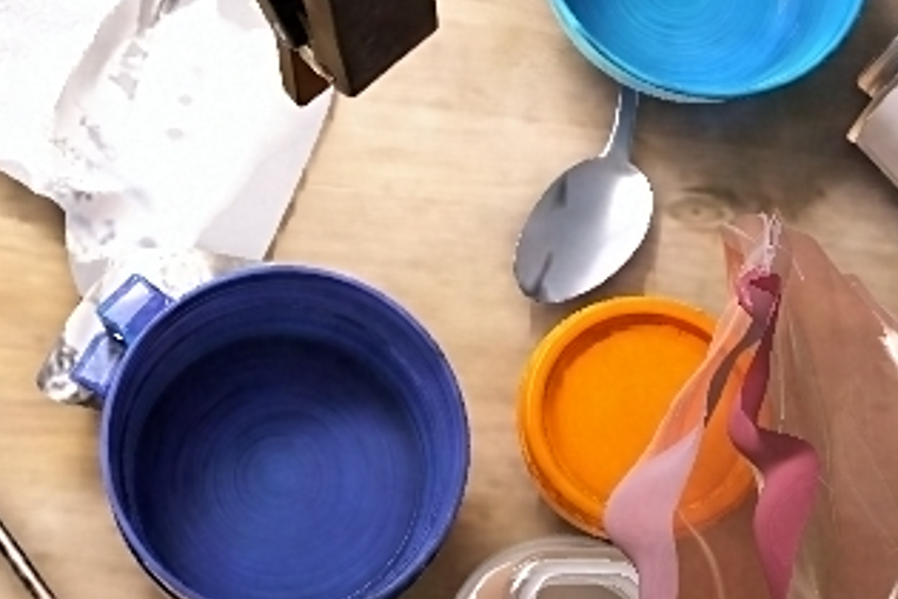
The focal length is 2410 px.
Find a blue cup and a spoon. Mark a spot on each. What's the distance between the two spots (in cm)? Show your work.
Blue cup: pixel (266, 423), depth ~ 75.5 cm
Spoon: pixel (574, 218), depth ~ 81.2 cm
Difference across the image ~ 12.0 cm
Depth difference = 81.2 - 75.5 = 5.7 cm
Distance = sqrt(difference across the image**2 + depth difference**2) = sqrt(12.0**2 + 5.7**2) = 13.3 cm
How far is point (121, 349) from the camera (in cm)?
74.8
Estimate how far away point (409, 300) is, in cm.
80.3
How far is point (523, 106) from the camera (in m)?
0.829
